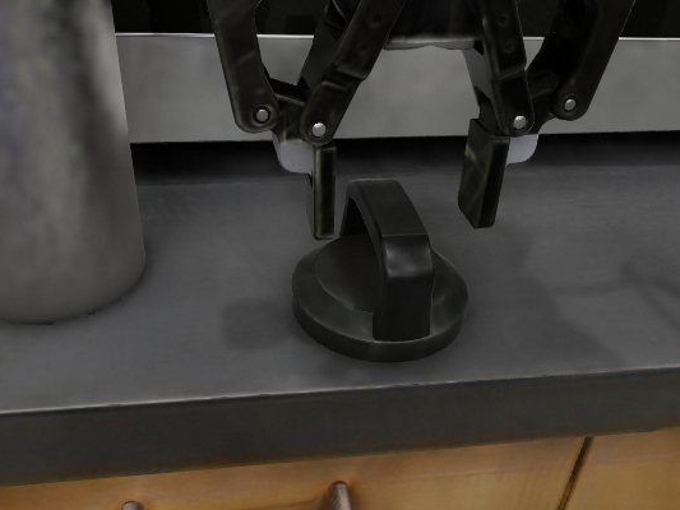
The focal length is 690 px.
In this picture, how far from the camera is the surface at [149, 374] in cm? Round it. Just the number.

26

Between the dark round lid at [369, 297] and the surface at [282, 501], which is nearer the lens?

dark round lid at [369, 297]

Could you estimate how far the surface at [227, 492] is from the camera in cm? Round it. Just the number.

32

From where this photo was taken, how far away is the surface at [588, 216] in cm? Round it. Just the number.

37

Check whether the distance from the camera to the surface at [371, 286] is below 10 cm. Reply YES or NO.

NO.

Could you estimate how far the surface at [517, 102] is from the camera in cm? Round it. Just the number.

23

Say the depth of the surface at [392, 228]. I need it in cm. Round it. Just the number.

25

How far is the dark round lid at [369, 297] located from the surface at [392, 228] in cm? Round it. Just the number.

3

